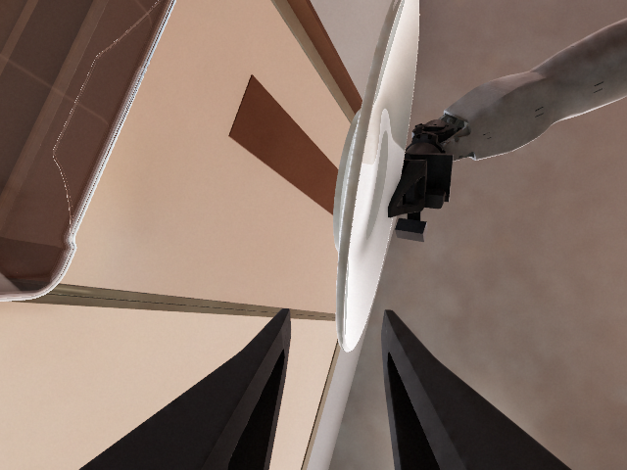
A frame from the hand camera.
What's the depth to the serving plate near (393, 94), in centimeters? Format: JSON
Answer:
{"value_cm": 24.7}
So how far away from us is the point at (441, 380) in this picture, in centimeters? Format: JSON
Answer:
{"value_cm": 6.6}
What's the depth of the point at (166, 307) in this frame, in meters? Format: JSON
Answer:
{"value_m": 0.597}
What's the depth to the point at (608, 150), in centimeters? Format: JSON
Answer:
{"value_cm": 132.2}
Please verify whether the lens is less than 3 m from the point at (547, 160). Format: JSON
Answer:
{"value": true}
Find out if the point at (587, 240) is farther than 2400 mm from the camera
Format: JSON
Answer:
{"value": false}
